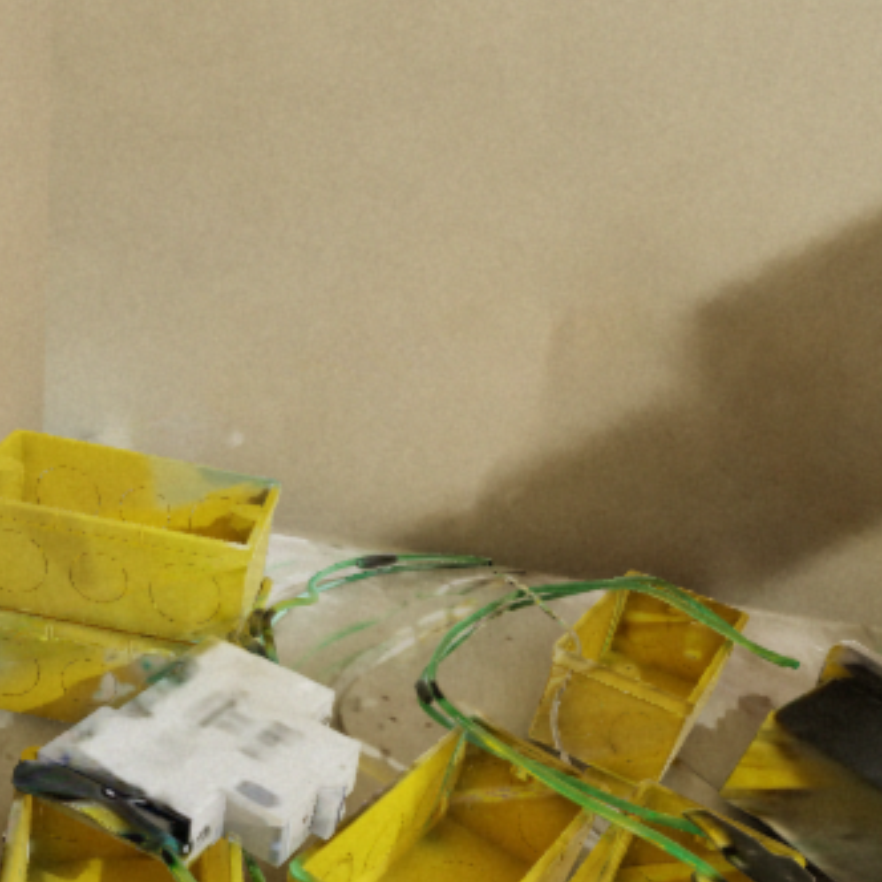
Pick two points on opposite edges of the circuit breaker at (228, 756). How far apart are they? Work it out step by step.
Real span ≈ 7.3 cm
Edge pixels: (140, 693), (334, 832)
Apparent span = √((334 − 140)² + (832 − 693)²) = 239 px
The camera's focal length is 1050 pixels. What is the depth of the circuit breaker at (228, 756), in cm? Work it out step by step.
Depth = focal length × real span / apparent span = 1050 × 7.3 / 239 = 32.1 cm
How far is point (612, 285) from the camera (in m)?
0.51
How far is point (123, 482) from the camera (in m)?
0.41
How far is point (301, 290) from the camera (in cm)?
50.2
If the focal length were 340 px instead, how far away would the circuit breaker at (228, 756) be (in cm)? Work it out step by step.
Depth = focal length × real span / apparent span = 340 × 7.3 / 239 = 10.4 cm
